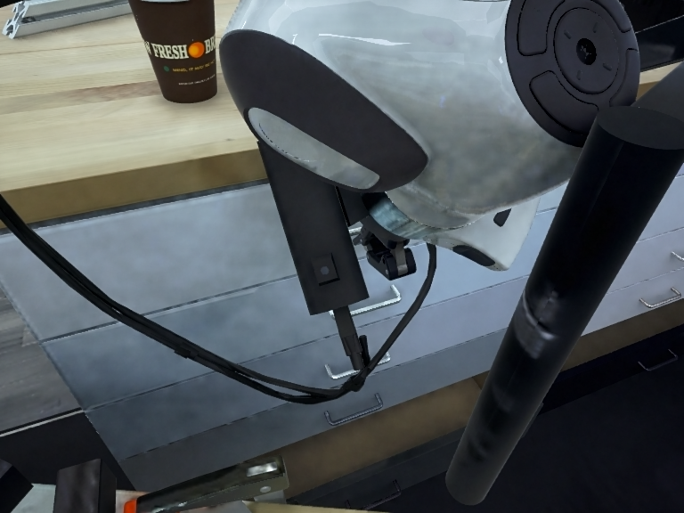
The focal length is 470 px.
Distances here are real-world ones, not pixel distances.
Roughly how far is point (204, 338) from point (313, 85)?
1.542 ft

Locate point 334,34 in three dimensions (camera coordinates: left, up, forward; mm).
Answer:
(3, 87, 183)

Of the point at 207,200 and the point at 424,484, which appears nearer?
the point at 207,200

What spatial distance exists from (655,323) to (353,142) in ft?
4.52

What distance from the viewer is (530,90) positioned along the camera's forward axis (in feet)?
0.55

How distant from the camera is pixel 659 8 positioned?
67.2 cm

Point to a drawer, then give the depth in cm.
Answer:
[160,424], 67.6 cm

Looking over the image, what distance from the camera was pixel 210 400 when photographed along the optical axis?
2.246ft

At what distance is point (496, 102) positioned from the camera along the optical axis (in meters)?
0.17

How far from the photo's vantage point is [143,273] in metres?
0.49

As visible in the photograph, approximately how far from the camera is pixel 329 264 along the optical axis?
12.48 inches

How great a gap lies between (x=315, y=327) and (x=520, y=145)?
52.3 centimetres

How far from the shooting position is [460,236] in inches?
12.03

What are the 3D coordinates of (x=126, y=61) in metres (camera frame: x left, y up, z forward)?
(0.275, 0.248, 0.598)

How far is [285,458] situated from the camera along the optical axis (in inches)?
38.12

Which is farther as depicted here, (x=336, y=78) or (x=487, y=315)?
(x=487, y=315)

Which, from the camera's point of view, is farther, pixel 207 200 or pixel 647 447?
pixel 647 447

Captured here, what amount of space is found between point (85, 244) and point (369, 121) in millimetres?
361
